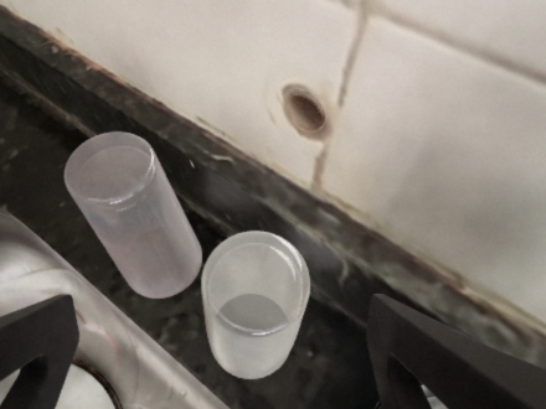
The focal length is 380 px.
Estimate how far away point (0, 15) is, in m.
0.349
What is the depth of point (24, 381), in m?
0.082
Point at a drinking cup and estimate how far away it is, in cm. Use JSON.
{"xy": [163, 248], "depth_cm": 23.7}
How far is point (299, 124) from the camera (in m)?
0.205
